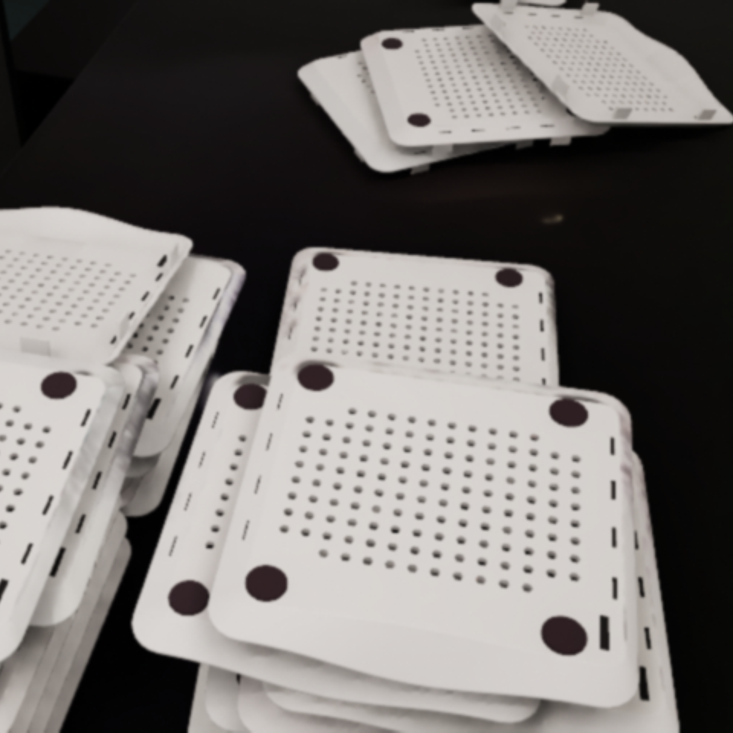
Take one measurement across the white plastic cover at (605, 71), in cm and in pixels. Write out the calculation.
Real size ≈ 11.3 cm
Edges: (498, 4), (693, 126)
Size in pixels = √((693 - 498)² + (126 - 4)²) = 230 px
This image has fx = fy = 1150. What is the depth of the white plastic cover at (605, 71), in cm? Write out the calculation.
Distance from the camera = focal length × real size / size in pixels = 1150 × 11.3 / 230 = 56.5 cm
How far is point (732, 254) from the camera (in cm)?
48.0
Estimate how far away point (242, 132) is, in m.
0.56
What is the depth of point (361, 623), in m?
0.27
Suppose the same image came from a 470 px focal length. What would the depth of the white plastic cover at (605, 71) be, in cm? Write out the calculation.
Distance from the camera = focal length × real size / size in pixels = 470 × 11.3 / 230 = 23.1 cm
